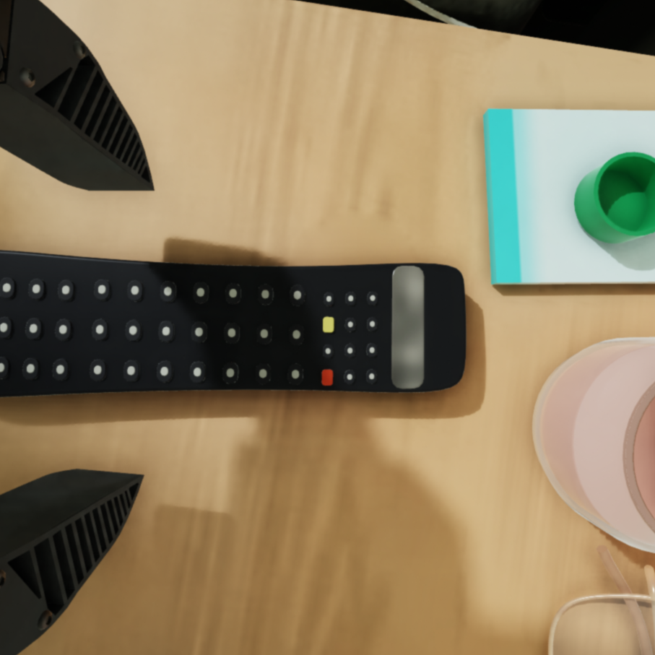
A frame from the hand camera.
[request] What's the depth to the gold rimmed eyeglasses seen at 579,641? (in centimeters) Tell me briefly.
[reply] I'd estimate 18.4 centimeters.
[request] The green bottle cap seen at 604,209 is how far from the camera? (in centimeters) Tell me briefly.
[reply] It's roughly 18.7 centimeters from the lens.
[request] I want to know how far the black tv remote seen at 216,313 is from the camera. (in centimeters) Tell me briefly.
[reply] 17.4 centimeters.
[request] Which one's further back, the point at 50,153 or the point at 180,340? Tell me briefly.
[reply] The farther one is the point at 180,340.
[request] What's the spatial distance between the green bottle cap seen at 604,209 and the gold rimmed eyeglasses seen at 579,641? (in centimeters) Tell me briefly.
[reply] About 16.0 centimeters apart.
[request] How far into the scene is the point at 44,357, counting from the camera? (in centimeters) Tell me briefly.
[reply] The point at 44,357 sits about 17.2 centimeters away.
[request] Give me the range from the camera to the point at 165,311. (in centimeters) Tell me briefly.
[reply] It's 17.3 centimeters away.
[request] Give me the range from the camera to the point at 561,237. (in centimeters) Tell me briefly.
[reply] It's about 18.8 centimeters away.
